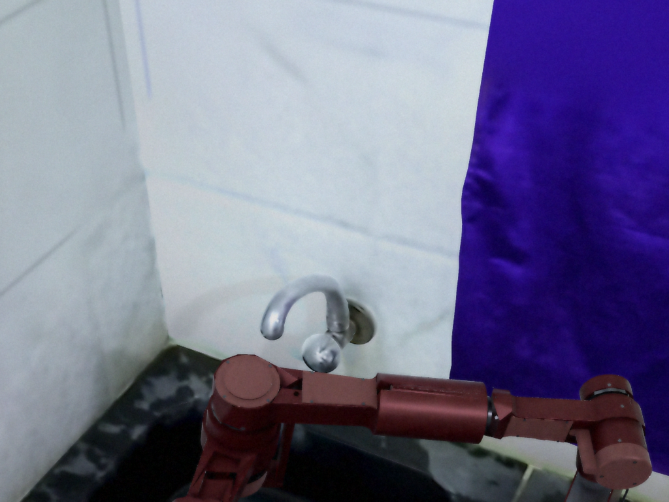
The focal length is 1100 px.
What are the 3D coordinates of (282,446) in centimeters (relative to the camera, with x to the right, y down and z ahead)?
(-5.1, 19.2, 108.7)

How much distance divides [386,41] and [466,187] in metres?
0.186

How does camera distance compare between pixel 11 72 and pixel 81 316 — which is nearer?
pixel 11 72

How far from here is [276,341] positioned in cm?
156.3

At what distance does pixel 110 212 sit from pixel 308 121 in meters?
0.313

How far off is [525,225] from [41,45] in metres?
0.582

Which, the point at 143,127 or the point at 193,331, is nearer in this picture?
the point at 143,127

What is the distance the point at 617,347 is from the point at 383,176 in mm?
337

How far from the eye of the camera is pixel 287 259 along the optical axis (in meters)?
1.460

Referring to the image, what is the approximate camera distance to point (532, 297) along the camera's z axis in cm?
129.7

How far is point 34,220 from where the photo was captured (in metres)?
1.310

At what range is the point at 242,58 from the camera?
1.308 meters

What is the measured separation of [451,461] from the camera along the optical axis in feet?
4.829

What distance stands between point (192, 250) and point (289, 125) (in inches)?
11.50

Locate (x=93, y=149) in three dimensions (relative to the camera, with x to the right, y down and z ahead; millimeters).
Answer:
(-302, -127, 1377)

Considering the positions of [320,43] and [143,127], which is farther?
[143,127]

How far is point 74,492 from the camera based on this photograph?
4.732ft

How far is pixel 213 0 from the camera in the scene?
1.280 metres

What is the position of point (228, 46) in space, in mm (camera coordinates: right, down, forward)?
(-125, -243, 1307)

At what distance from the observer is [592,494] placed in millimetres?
1184

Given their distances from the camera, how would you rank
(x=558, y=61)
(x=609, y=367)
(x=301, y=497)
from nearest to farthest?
1. (x=558, y=61)
2. (x=609, y=367)
3. (x=301, y=497)

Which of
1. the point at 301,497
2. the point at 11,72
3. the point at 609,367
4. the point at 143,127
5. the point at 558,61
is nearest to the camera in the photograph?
the point at 558,61

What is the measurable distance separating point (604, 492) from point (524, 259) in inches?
10.76
